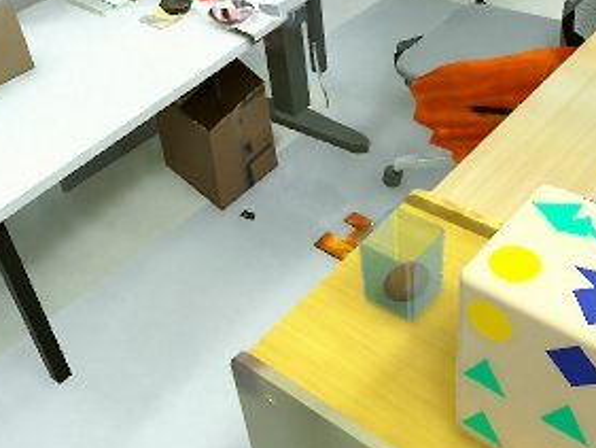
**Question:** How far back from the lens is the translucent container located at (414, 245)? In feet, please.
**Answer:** About 2.4 ft from the camera.

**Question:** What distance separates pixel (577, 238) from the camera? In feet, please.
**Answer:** I'd estimate 1.7 ft.

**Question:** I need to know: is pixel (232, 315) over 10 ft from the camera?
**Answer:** No

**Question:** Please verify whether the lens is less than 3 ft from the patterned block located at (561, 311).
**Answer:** Yes

